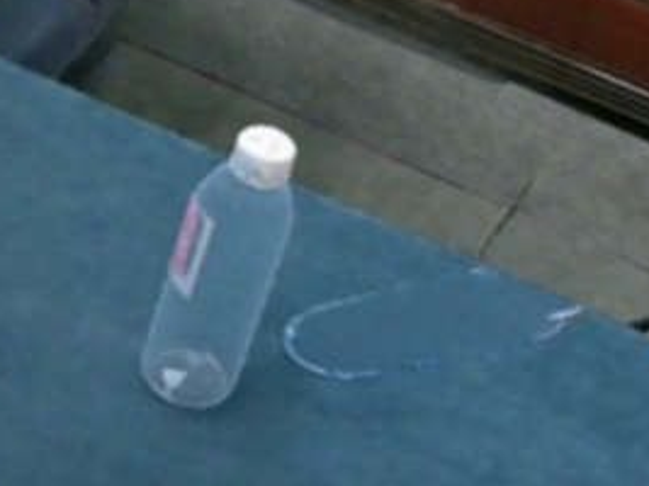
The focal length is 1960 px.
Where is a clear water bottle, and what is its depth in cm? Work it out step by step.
Location: (205, 307)
Endpoints: (168, 270), (264, 302)
Span in the image = sqrt((264 - 168)^2 + (302 - 270)^2) = 101 px
Physical span: about 5.4 cm
Depth = focal length * physical span / span in the image = 1960 * 5.4 / 101 = 104.8 cm
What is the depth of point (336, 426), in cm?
108.6
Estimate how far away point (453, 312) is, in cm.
120.1
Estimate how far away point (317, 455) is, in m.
1.062
